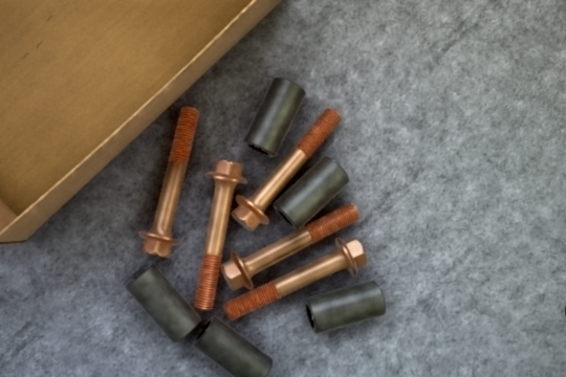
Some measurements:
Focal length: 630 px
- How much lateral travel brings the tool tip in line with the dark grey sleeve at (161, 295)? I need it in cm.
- left: 3.7cm
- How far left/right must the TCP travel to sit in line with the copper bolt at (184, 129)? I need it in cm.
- left: 2.7cm
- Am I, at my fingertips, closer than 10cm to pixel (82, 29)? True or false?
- false
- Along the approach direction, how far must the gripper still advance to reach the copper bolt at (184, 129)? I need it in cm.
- approx. 19.9cm
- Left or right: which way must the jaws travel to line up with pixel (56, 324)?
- left
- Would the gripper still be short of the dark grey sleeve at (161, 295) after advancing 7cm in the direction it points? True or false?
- true
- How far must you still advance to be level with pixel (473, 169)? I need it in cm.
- approx. 20.6cm
